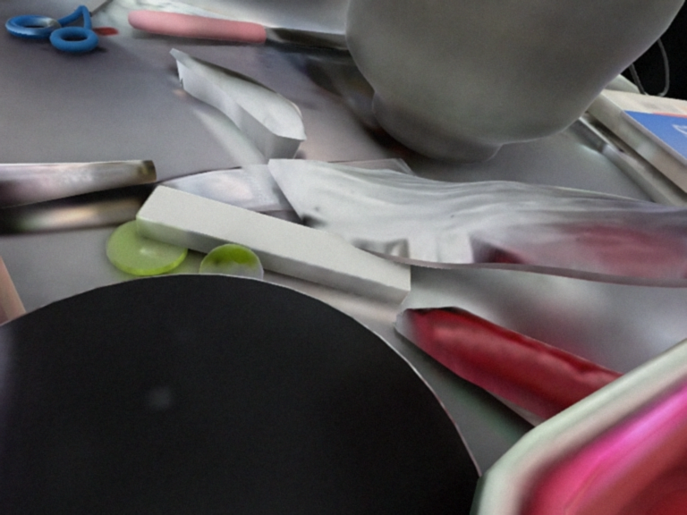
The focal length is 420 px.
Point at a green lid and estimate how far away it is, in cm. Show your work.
Location: (132, 251)
Opposite edges: (109, 235), (172, 268)
Size in the image = √((172 - 109)² + (268 - 235)²) = 71 px
Physical size ≈ 3.4 cm
Distance from the camera = focal length × physical size / size in the image = 420 × 3.4 / 71 = 20.1 cm
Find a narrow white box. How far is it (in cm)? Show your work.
Location: (163, 214)
Opposite edges: (141, 208), (410, 280)
Size in the image = √((410 - 141)² + (280 - 208)²) = 278 px
Physical size ≈ 13.5 cm
Distance from the camera = focal length × physical size / size in the image = 420 × 13.5 / 278 = 20.4 cm
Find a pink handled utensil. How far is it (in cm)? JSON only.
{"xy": [185, 29], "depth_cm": 35.2}
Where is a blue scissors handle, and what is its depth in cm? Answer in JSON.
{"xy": [75, 46], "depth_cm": 30.0}
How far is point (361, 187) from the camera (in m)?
0.245
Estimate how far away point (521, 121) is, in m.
0.264
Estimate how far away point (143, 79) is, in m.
0.305
